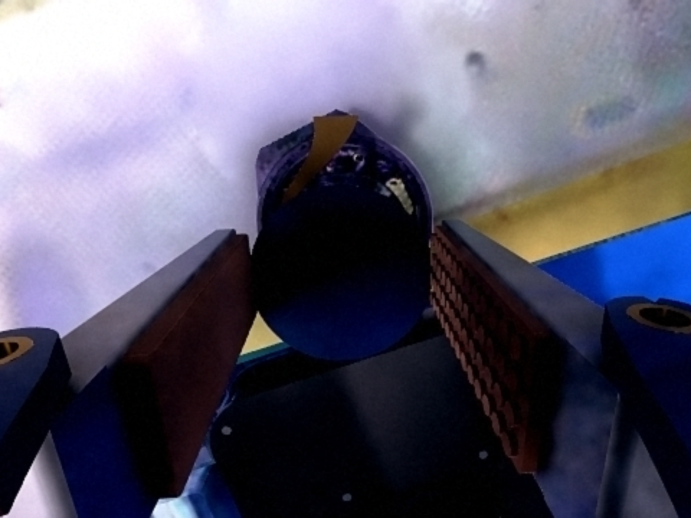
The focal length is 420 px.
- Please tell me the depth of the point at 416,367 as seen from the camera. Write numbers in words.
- five hundred thirty-five millimetres
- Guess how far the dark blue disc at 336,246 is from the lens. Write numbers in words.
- ninety-seven millimetres
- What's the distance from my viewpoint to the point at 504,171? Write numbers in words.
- one hundred eighteen millimetres
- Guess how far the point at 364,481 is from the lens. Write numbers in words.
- five hundred seventy-three millimetres
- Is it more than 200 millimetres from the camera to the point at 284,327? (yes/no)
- no
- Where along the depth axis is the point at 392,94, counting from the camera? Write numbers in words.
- one hundred thirteen millimetres
